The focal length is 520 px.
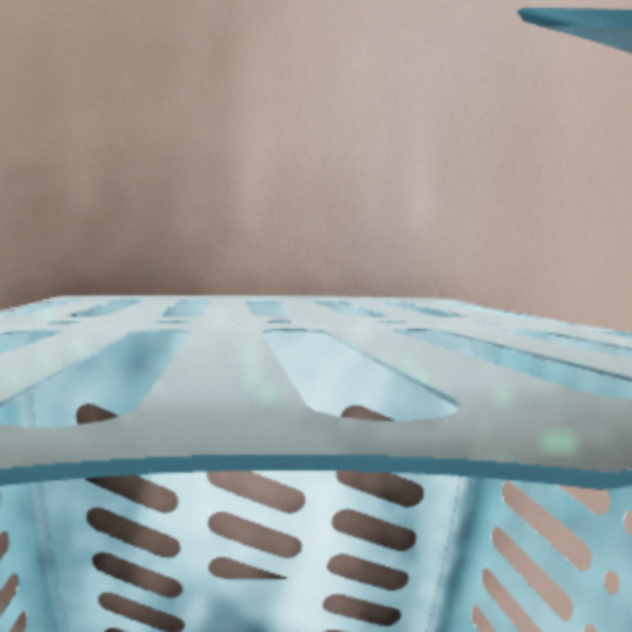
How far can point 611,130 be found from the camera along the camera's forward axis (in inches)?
6.31

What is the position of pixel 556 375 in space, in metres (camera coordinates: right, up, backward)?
(0.064, -0.015, -0.127)

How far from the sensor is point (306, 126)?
14.3 centimetres

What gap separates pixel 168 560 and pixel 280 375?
0.494 feet

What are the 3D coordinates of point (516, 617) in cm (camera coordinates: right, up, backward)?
(9.1, -12.6, -18.6)

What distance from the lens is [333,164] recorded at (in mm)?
146

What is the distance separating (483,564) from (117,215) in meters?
0.161

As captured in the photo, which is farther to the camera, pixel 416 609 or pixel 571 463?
pixel 416 609

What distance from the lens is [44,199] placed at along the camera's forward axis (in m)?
0.133

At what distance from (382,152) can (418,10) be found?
0.050 metres

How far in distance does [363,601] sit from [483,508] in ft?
0.184

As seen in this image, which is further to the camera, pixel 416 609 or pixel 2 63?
pixel 416 609

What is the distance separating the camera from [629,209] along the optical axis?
16.6cm

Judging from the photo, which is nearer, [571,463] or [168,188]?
[571,463]

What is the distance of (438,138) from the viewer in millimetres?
150

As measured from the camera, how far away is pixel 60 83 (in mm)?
129

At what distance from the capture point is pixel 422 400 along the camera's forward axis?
159mm
